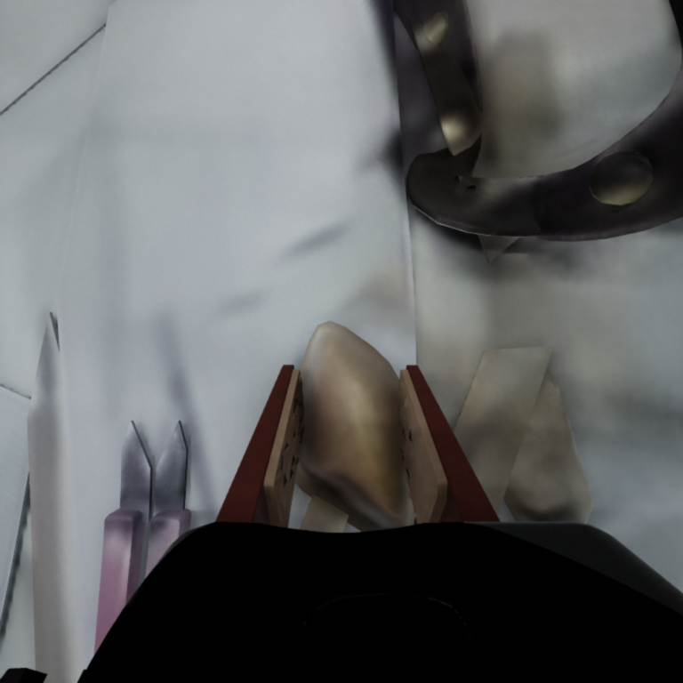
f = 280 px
How much farther off is the pink thread snips at pixel column 134, row 503 than the studded bag at pixel column 608, row 187?
Options: 0.022 m | 0.042 m
Answer: 0.022 m
How far is the studded bag at pixel column 608, row 187 to the pink thread snips at pixel column 134, row 503?
Options: 0.065 m | 0.171 m | 0.277 m | 0.105 m
Answer: 0.171 m
What distance separates the spot at pixel column 100, row 156 from the spot at pixel column 307, row 495?
Options: 0.285 m | 0.154 m
Answer: 0.154 m
Roughly how far is the spot at pixel column 112, row 213 from the spot at pixel column 248, row 232 in the actual scene?
Options: 0.013 m | 0.109 m | 0.027 m | 0.054 m
Answer: 0.054 m
Find the distance between the spot at pixel column 307, row 495 and the camera.
Options: 0.048 m | 0.137 m | 0.068 m | 0.097 m
Answer: 0.097 m
0.06 m — is the spot at pixel column 477, row 383 closer than that to the camera?
Options: Yes | No
Answer: No
Tell me the distance from the viewpoint to the spot at pixel column 100, row 156.
Options: 0.187 m | 0.111 m
Answer: 0.111 m
Please tell me the depth of the spot at pixel column 257, row 293 as seen from the camera.
Options: 0.028 m | 0.015 m | 0.054 m | 0.105 m
Answer: 0.105 m
